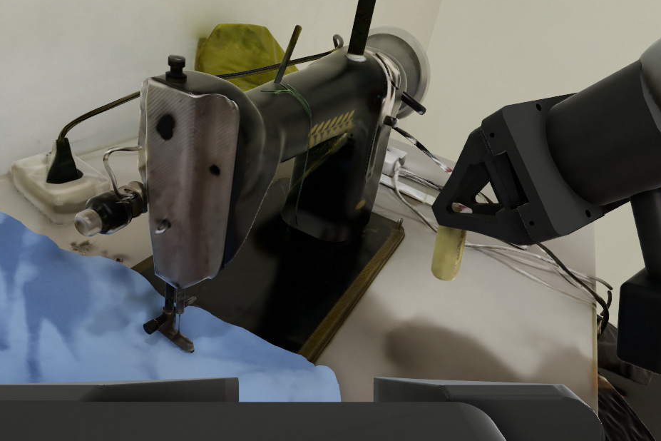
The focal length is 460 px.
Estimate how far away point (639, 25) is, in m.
1.416
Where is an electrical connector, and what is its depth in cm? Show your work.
Pixel: (63, 180)
Edge pixels: (33, 204), (79, 158)
Size in the image = √((79 − 33)² + (204 − 158)²) = 65 px
True size ≈ 6.6 cm
Distance from the camera = focal length × true size ÷ size in the image = 460 × 6.6 ÷ 65 = 46.7 cm
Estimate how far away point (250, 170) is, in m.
0.271
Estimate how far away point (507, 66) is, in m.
1.627
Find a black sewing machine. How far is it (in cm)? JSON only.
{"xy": [322, 254], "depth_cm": 47.2}
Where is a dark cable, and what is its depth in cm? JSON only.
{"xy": [600, 329], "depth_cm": 51.0}
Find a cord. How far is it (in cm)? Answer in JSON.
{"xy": [87, 116], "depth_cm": 41.4}
